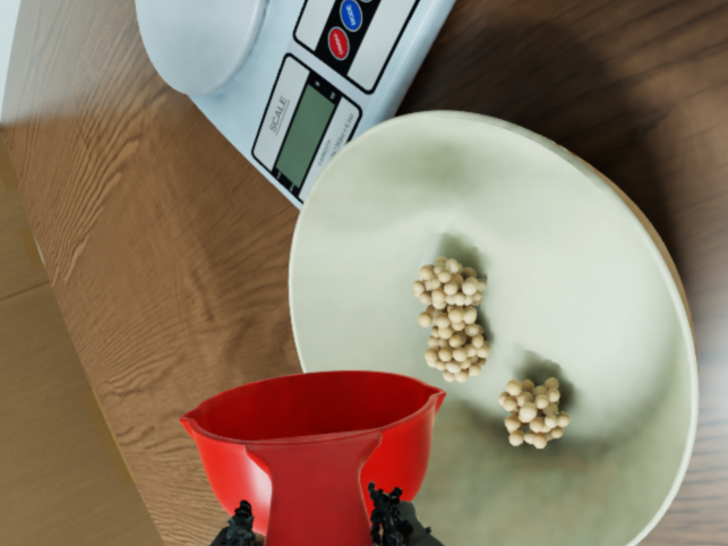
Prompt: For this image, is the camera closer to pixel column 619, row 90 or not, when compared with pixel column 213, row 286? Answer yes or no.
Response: yes

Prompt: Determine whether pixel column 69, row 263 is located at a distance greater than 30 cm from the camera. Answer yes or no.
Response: yes

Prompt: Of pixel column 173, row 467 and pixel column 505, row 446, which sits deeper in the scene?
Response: pixel column 173, row 467

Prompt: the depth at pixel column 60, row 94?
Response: 57.3 cm

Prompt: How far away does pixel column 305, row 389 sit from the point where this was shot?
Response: 17.6 cm

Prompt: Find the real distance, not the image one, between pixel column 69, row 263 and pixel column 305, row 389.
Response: 67.3 cm

